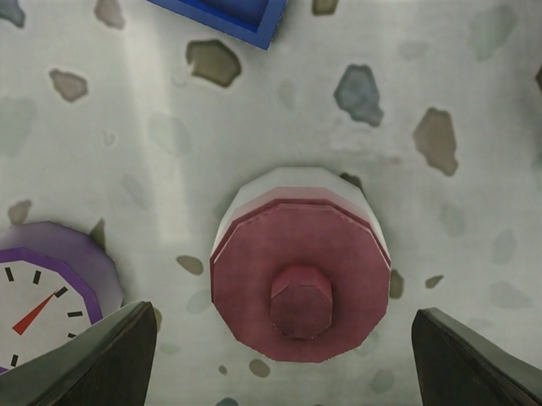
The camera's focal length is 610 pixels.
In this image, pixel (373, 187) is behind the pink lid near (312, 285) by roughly 3.5 centimeters.
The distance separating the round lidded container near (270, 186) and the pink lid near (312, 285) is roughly 3.3 centimeters.
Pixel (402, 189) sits 18.1 centimeters from the camera.
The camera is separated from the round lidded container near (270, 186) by 16.6 centimeters.
